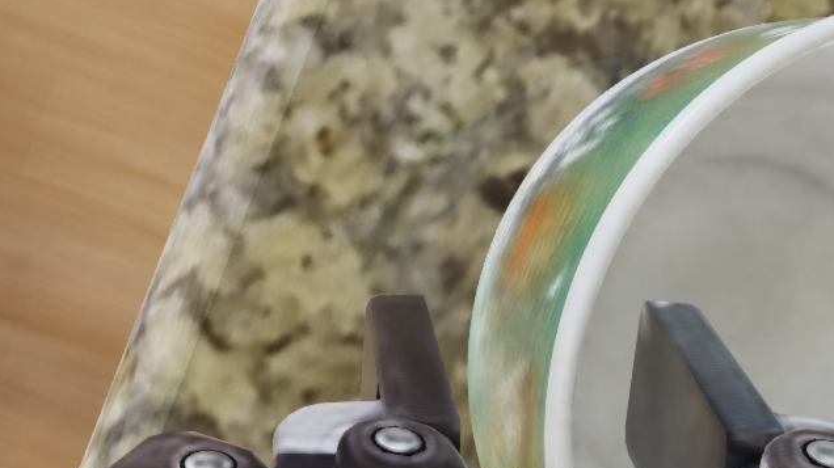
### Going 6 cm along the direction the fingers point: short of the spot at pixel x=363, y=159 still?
yes

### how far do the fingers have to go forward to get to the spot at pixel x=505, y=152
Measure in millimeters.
The approach-axis offset between the TCP and the spot at pixel x=505, y=152 is 92 mm.

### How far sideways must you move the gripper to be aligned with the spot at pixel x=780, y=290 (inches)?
The lateral move that lines the hand up with the spot at pixel x=780, y=290 is 2.6 in to the right.

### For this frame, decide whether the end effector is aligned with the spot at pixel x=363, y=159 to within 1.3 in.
yes

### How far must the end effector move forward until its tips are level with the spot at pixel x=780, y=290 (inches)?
The approach-axis offset between the TCP and the spot at pixel x=780, y=290 is 3.2 in.

